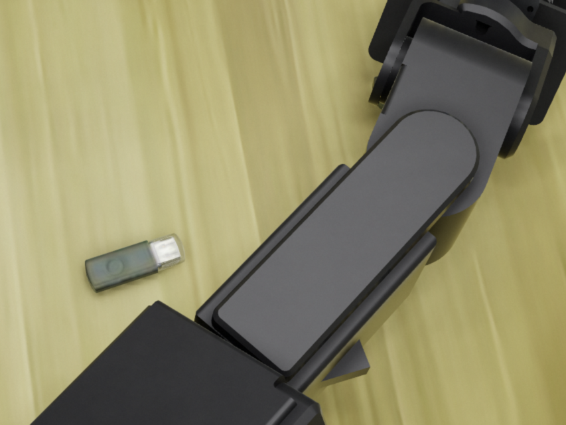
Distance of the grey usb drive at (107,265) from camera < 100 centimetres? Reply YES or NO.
YES
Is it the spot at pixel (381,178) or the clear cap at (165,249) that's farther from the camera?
The clear cap at (165,249), by depth.
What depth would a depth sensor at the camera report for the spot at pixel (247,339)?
The depth is 63.6 centimetres.
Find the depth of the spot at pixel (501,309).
Depth: 83.8 centimetres.
